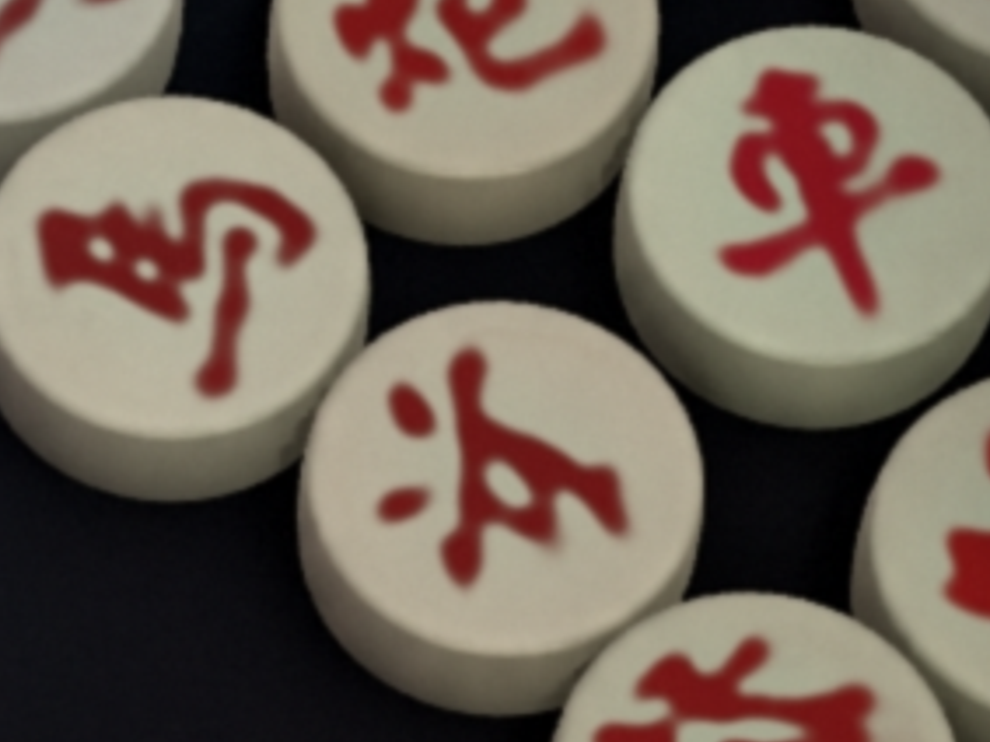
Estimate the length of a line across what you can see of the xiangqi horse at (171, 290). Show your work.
Physical size ≈ 2.8 cm
Edges: (171, 98), (171, 499)
Size in the image = 499 − 98 = 401 px
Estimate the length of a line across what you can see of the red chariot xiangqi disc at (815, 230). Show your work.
Physical size ≈ 2.8 cm
Edges: (815, 28), (815, 429)
Size in the image = 429 − 28 = 401 px
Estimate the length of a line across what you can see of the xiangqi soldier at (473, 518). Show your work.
Physical size ≈ 2.8 cm
Edges: (339, 640), (646, 362)
Size in the image = √((646 − 339)² + (640 − 362)²) = 414 px
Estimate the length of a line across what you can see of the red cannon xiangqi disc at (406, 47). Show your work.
Physical size ≈ 2.6 cm
Edges: (270, 47), (656, 47)
Size in the image = 656 − 270 = 386 px
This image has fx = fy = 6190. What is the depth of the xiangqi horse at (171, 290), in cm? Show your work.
Depth = focal length × physical size ÷ size in the image = 6190 × 2.8 ÷ 401 = 43.2 cm
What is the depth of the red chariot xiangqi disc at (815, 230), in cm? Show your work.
Depth = focal length × physical size ÷ size in the image = 6190 × 2.8 ÷ 401 = 43.2 cm
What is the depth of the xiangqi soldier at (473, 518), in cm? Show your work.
Depth = focal length × physical size ÷ size in the image = 6190 × 2.8 ÷ 414 = 41.9 cm
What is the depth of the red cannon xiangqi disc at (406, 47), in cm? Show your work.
Depth = focal length × physical size ÷ size in the image = 6190 × 2.6 ÷ 386 = 41.7 cm
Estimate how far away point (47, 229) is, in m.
0.41
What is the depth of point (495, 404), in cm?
40.9
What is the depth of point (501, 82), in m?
0.42
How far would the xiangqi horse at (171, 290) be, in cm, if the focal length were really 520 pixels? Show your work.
Depth = focal length × physical size ÷ size in the image = 520 × 2.8 ÷ 401 = 3.6 cm
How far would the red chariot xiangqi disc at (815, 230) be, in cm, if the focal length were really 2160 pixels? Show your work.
Depth = focal length × physical size ÷ size in the image = 2160 × 2.8 ÷ 401 = 15.1 cm
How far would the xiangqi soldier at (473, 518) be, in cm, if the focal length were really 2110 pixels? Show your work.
Depth = focal length × physical size ÷ size in the image = 2110 × 2.8 ÷ 414 = 14.3 cm
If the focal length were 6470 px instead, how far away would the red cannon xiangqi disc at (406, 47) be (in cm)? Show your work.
Depth = focal length × physical size ÷ size in the image = 6470 × 2.6 ÷ 386 = 43.6 cm
